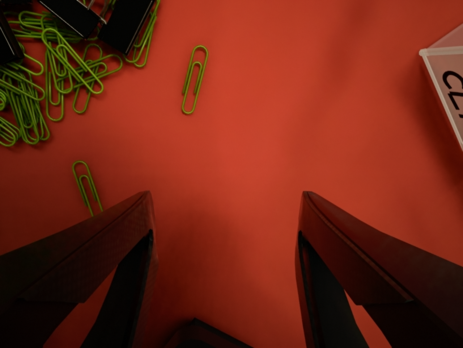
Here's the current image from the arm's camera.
How would the gripper need to translate, in its own coordinates, for its tips to touch the green paper clip at (x=96, y=61)?
a: 5.6 cm left, then 2.7 cm up, then 7.0 cm forward b: 5.6 cm right, then 2.7 cm down, then 7.0 cm forward c: 5.6 cm right, then 2.7 cm up, then 7.0 cm forward d: 5.6 cm left, then 2.7 cm down, then 7.0 cm forward
a: 5.6 cm left, then 2.7 cm up, then 7.0 cm forward
How would the gripper need to translate, in its own coordinates, for its tips to touch the black binder clip at (x=134, y=14)?
a: 3.7 cm right, then 4.6 cm up, then 6.9 cm forward b: 3.7 cm right, then 4.6 cm down, then 6.9 cm forward c: 3.7 cm left, then 4.6 cm down, then 6.9 cm forward d: 3.7 cm left, then 4.6 cm up, then 6.9 cm forward
d: 3.7 cm left, then 4.6 cm up, then 6.9 cm forward
How would the gripper need to translate, in its own coordinates, for its tips to touch the spot at (x=172, y=289)?
a: 3.0 cm left, then 9.1 cm up, then 4.8 cm forward b: 3.0 cm left, then 9.1 cm down, then 4.8 cm forward c: 3.0 cm right, then 9.1 cm up, then 4.8 cm forward d: 3.0 cm right, then 9.1 cm down, then 4.8 cm forward
b: 3.0 cm left, then 9.1 cm down, then 4.8 cm forward
How would the gripper need to translate, in its own coordinates, for its tips to touch the spot at (x=253, y=233)?
a: 1.4 cm right, then 6.3 cm down, then 6.2 cm forward b: 1.4 cm right, then 6.3 cm up, then 6.2 cm forward
a: 1.4 cm right, then 6.3 cm down, then 6.2 cm forward
Tell me the sideways distance I'd have to cover to line up with the spot at (x=410, y=135).
a: 9.8 cm left b: 9.8 cm right
b: 9.8 cm right
How far does the TCP still need to travel forward to reach the level of the spot at (x=410, y=135)?
a: 33.2 cm b: 4.5 cm c: 8.7 cm d: 17.0 cm
c: 8.7 cm
